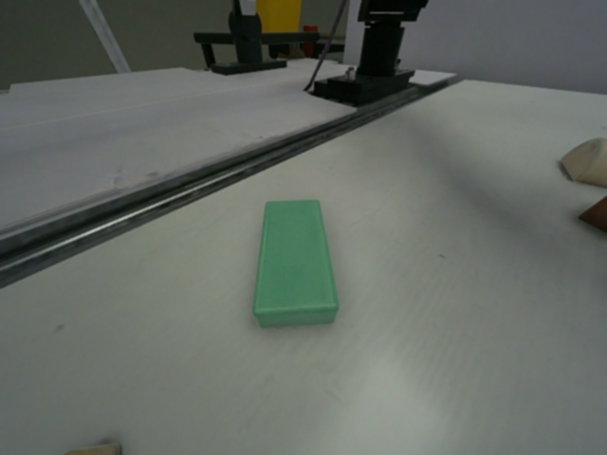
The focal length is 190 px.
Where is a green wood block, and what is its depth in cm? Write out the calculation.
Position in the image: (281, 269)
Edges: (258, 265), (330, 262)
Apparent span = √((330 - 258)² + (265 - 262)²) = 72 px
Physical span ≈ 2.9 cm
Distance from the camera = focal length · physical span / apparent span = 190 · 2.9 / 72 = 7.7 cm
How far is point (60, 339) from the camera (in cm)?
7.3
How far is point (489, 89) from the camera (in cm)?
37.4
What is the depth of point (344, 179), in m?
0.15
